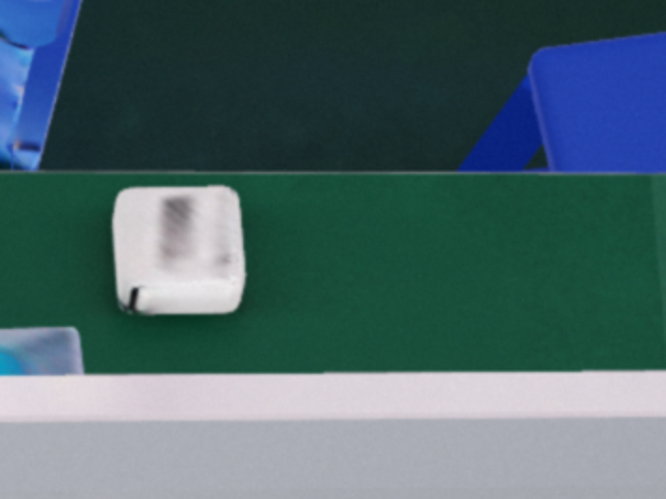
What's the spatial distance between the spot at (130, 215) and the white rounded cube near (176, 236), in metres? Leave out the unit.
0.04

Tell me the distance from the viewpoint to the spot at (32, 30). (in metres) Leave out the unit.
4.70

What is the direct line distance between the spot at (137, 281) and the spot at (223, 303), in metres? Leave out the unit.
0.07

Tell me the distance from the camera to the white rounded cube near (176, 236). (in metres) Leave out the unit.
4.44

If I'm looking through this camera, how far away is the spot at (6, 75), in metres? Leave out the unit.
4.84

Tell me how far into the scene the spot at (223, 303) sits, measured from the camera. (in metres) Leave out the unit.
4.46

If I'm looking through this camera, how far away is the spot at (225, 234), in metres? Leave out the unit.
4.44

